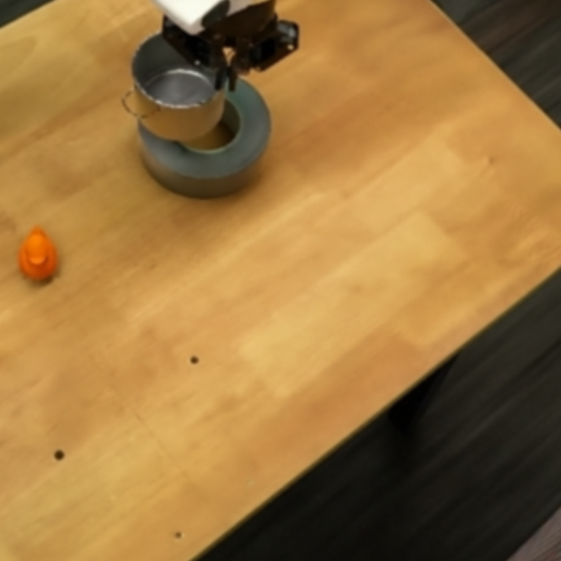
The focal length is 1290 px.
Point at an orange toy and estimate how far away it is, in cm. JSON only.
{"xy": [37, 262], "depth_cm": 126.2}
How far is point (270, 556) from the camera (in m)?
1.934
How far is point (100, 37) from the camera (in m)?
1.461
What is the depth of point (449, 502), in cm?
202.2
